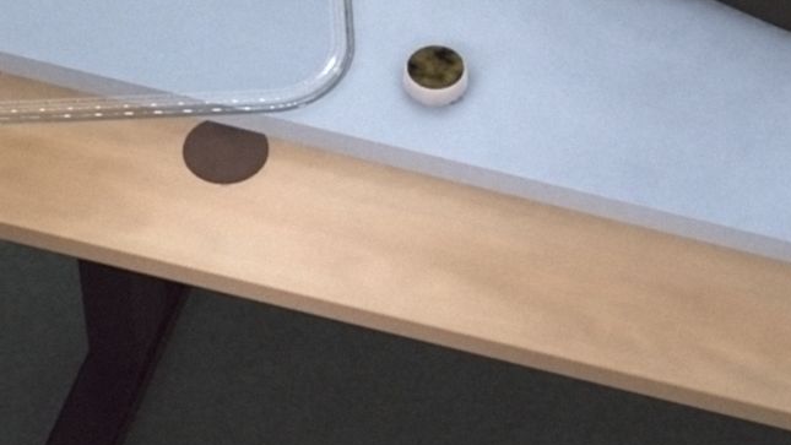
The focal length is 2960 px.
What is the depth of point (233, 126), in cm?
170.2
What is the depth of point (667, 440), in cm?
224.7
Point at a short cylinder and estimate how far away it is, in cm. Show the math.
Location: (435, 85)
Opposite edges: (404, 75), (467, 75)
Size in the image = 467 - 404 = 63 px
True size: about 3.6 cm
Depth = focal length * true size / size in the image = 2960 * 3.6 / 63 = 169.1 cm
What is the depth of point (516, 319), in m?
1.618
